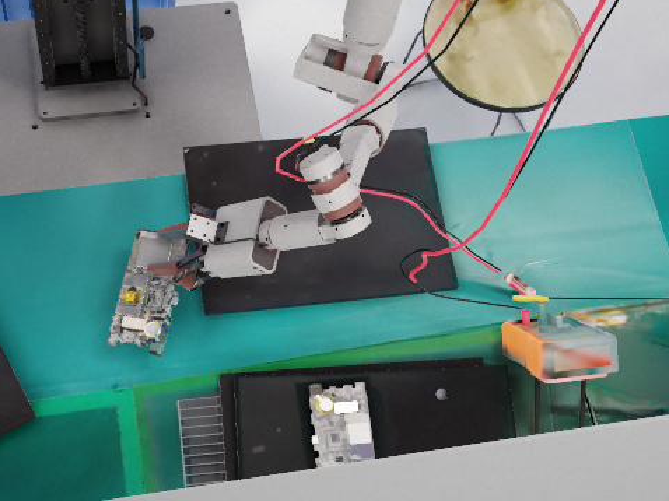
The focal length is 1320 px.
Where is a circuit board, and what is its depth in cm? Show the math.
Position in the image: (150, 325)
Opposite edges: (122, 284), (178, 300)
Size in pixels = √((178 − 122)² + (300 − 284)²) = 58 px
Physical size ≈ 7.5 cm
Depth = focal length × physical size / size in pixels = 1320 × 7.5 / 58 = 170.7 cm
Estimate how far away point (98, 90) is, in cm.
222.3
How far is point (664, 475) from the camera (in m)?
0.437
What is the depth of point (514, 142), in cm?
188.7
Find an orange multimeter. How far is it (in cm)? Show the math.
Position in the image: (536, 350)
Opposite edges: (533, 375), (617, 344)
Size in pixels = √((617 − 533)² + (375 − 344)²) = 90 px
Physical size ≈ 10.6 cm
Depth = focal length × physical size / size in pixels = 1320 × 10.6 / 90 = 155.5 cm
